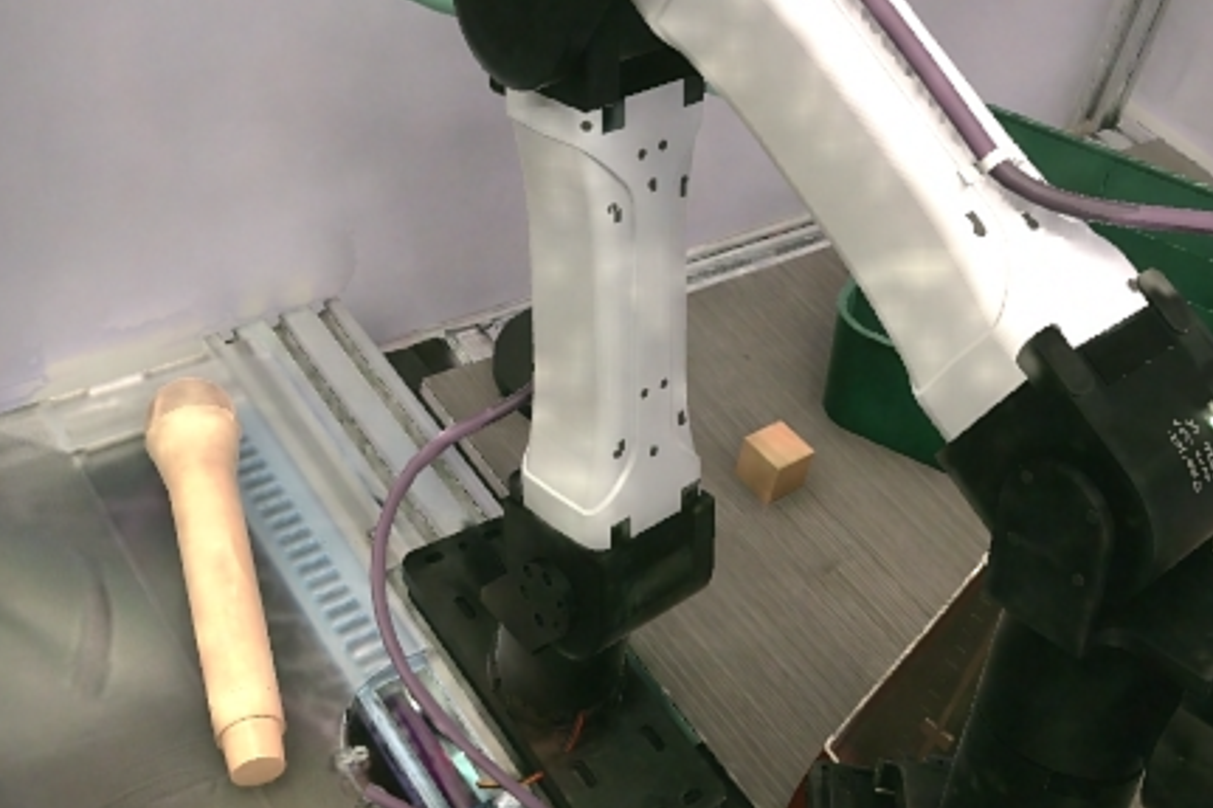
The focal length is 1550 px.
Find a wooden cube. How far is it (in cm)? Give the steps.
Pixel: (783, 454)
Endpoints: (751, 486), (796, 436)
Size in the image = √((796 − 751)² + (486 − 436)²) = 67 px
Actual size ≈ 3.9 cm
Depth = focal length × actual size / size in the image = 1550 × 3.9 / 67 = 90.2 cm
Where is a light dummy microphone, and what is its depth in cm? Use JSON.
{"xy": [251, 708], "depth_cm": 69.9}
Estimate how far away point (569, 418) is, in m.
0.62
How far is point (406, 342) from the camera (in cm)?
102.3
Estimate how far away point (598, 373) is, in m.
0.60
